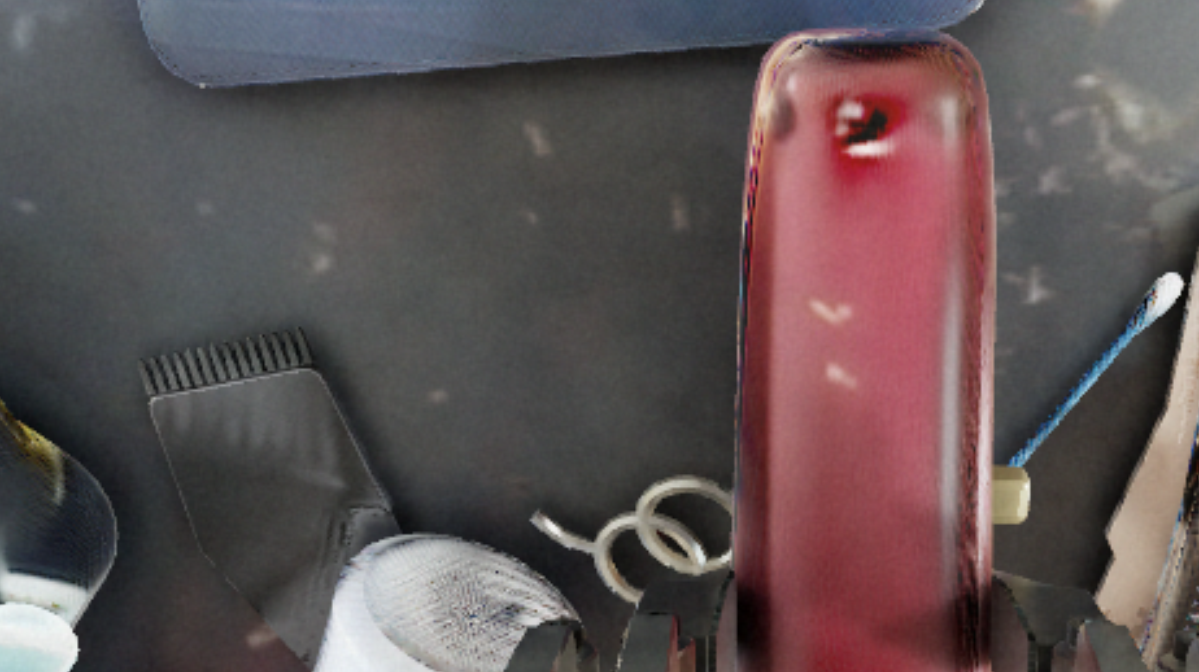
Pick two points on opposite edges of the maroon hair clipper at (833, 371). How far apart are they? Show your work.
Physical size ~ 4.1 cm
Edges: (737, 368), (993, 377)
Size in pixels = sqrt((993 - 737)**2 + (377 - 368)**2) = 256 px
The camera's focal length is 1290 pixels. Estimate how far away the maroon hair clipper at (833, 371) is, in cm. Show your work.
Distance = focal length * physical size / size in pixels = 1290 * 4.1 / 256 = 20.7 cm
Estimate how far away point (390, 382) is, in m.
0.283
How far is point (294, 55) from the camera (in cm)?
24.5
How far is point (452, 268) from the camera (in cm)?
27.1
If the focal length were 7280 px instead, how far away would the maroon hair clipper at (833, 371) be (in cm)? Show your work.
Distance = focal length * physical size / size in pixels = 7280 * 4.1 / 256 = 116.6 cm
